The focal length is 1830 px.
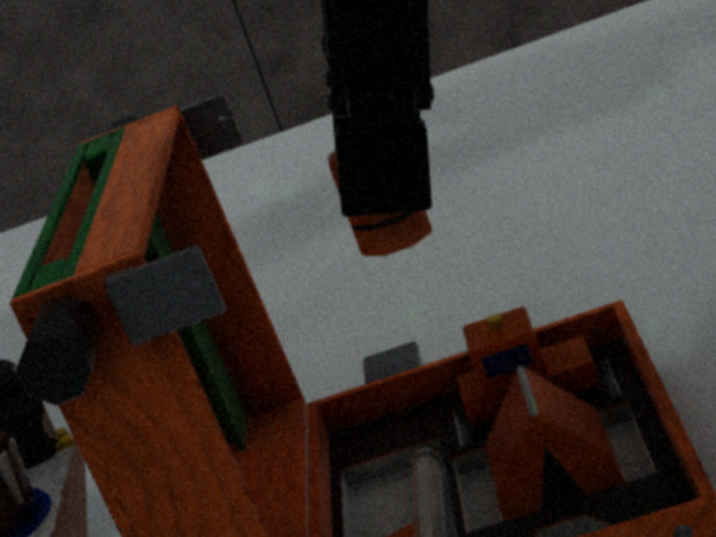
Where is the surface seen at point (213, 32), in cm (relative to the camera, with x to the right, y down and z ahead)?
(-11.2, -18.3, 142.2)

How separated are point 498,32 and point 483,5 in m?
0.03

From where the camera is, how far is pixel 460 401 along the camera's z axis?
483 millimetres

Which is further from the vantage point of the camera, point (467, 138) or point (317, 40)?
point (317, 40)

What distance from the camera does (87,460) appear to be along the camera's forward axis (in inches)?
14.37

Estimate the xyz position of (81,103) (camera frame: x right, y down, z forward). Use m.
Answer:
(-0.209, -0.124, 1.379)

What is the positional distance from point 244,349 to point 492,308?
0.11 meters

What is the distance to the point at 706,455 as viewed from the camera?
43.4 centimetres

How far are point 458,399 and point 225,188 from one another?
333 millimetres

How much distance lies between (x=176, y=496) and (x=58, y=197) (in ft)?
0.28

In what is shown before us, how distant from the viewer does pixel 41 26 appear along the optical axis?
1356 millimetres

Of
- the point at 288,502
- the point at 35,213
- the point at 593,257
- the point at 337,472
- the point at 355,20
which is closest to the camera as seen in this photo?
the point at 355,20

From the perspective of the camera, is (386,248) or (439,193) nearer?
(386,248)

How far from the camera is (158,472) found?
366 mm

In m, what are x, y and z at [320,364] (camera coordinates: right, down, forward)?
(-0.012, 0.030, 0.570)

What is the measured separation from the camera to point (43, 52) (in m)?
1.36

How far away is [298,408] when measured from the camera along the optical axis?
0.48m

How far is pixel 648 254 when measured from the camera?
56.3cm

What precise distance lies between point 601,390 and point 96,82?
0.98 metres

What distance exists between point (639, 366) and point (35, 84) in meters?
0.98

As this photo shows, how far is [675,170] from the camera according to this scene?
62.4cm

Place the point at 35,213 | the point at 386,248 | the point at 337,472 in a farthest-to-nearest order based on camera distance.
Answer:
the point at 35,213 > the point at 337,472 > the point at 386,248

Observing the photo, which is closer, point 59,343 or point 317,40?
point 59,343
